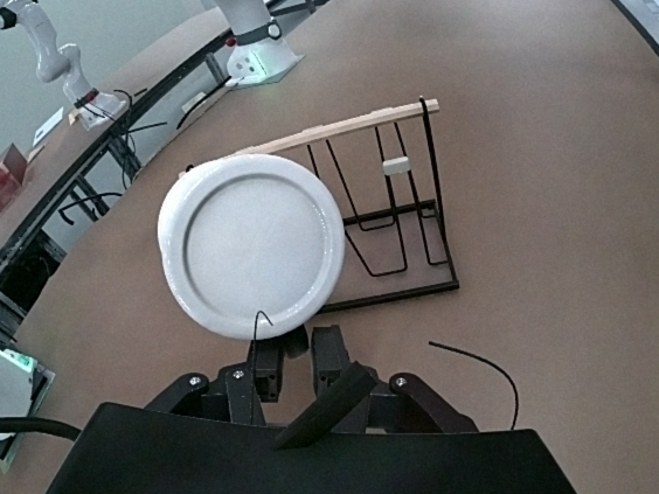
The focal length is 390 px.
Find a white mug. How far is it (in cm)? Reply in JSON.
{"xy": [216, 210], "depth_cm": 16.3}
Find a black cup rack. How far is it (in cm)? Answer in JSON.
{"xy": [420, 262], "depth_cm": 41.0}
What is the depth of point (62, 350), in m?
0.554
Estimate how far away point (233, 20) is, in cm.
84.7
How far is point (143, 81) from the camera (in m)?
1.654
